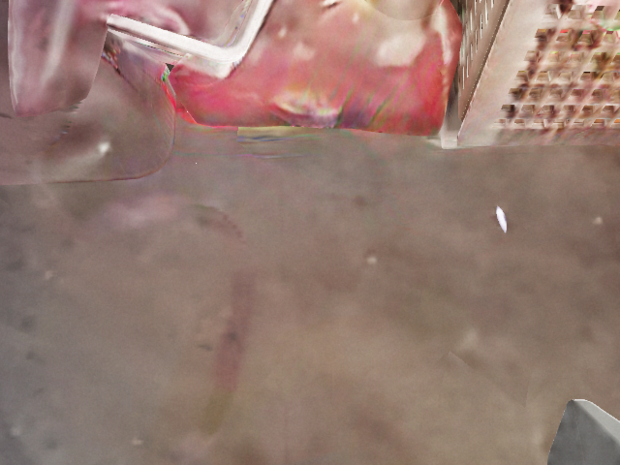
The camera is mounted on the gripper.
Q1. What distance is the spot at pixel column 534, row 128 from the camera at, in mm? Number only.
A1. 752

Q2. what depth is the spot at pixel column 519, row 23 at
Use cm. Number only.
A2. 56.8

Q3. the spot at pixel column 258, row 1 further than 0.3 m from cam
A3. yes

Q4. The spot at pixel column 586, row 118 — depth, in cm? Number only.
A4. 72.7

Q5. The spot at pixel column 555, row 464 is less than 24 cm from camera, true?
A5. yes

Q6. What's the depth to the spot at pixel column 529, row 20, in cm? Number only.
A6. 56.4

